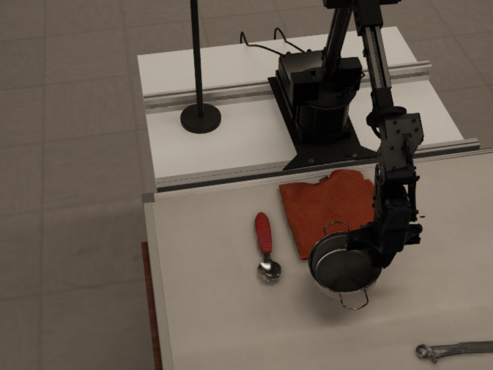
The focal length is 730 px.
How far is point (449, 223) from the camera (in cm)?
113.4
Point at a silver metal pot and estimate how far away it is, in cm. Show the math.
Position in the image: (335, 264)
Edges: (317, 241), (369, 292)
Apparent span = √((369 − 317)² + (292 − 241)²) = 73 px
Real span ≈ 9.9 cm
Distance from the camera = focal length × real span ÷ apparent span = 730 × 9.9 ÷ 73 = 99.0 cm
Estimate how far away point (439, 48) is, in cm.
270.9
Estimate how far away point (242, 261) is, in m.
1.089
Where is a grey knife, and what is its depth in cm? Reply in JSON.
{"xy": [470, 347], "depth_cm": 97.3}
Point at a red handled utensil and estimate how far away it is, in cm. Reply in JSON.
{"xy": [264, 237], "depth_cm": 110.5}
